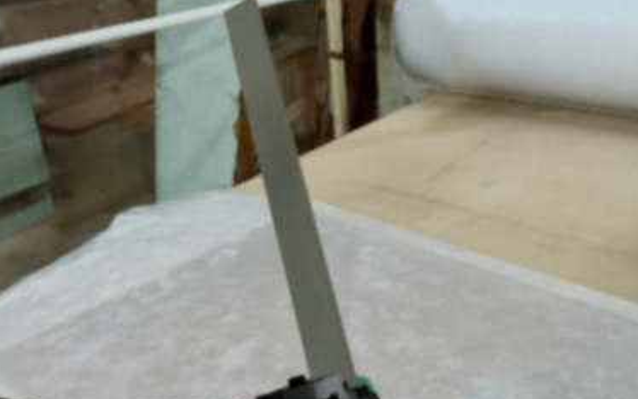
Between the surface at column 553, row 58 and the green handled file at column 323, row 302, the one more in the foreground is the green handled file at column 323, row 302.
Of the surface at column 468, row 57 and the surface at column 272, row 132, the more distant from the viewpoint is the surface at column 468, row 57.
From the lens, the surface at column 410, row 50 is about 158 cm away.
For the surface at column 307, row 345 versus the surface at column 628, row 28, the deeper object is the surface at column 628, row 28.
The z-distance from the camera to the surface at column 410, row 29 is 156 cm.
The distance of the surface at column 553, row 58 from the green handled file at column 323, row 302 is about 120 cm.
